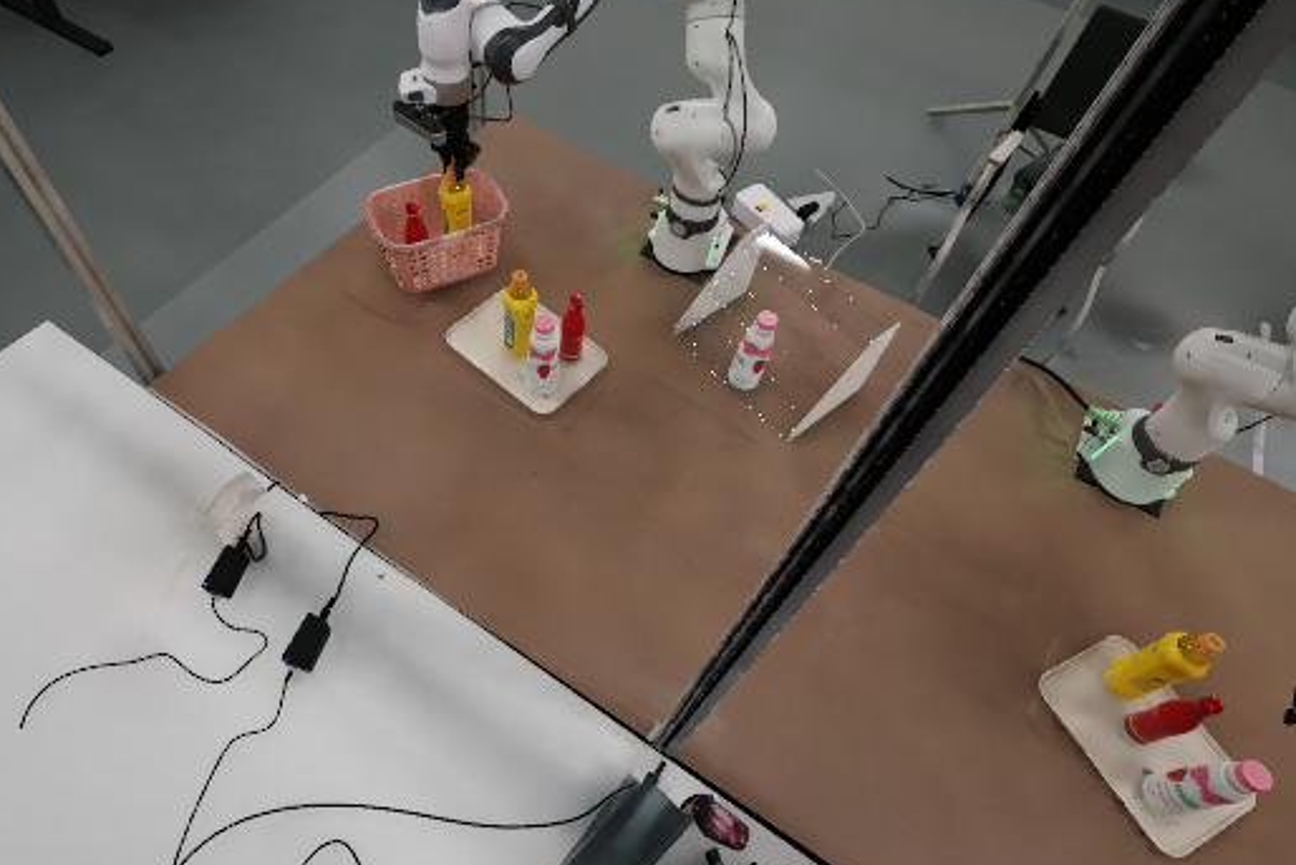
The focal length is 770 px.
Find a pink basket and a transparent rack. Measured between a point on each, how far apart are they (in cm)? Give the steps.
Pink basket: pixel (402, 268), depth ≈ 164.4 cm
Transparent rack: pixel (790, 341), depth ≈ 160.5 cm
Offset across the image ≈ 83.1 cm
Depth offset = 164.4 - 160.5 = 3.9 cm
Straight-line distance = sqrt(offset across the image^2 + depth offset^2) = sqrt(83.1^2 + 3.9^2) = 83.2 cm
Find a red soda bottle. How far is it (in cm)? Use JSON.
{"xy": [1188, 717], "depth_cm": 117.5}
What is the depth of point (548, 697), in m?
1.272
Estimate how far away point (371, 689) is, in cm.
125.9
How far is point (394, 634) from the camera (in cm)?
131.1
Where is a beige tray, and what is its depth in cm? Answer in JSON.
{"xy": [477, 334], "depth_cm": 167.5}
